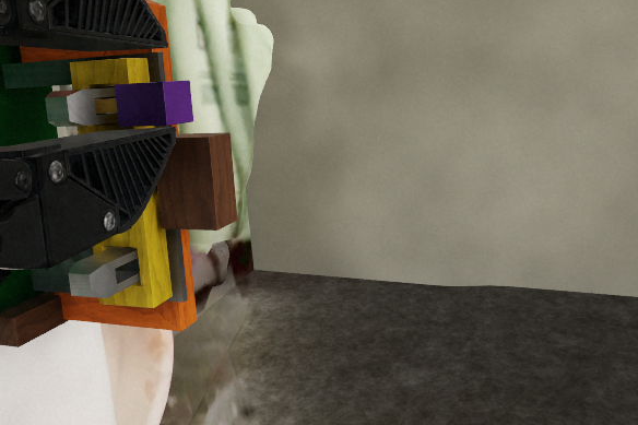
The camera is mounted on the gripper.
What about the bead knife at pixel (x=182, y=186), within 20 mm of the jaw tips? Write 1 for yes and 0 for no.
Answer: 0
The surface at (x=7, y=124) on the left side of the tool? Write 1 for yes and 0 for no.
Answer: 1
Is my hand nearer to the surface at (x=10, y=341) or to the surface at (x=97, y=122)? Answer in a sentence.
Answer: Considering the surface at (x=10, y=341) and the surface at (x=97, y=122), the one nearest the gripper tips turns out to be the surface at (x=97, y=122).
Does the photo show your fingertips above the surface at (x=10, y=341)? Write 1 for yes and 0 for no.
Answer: 1.
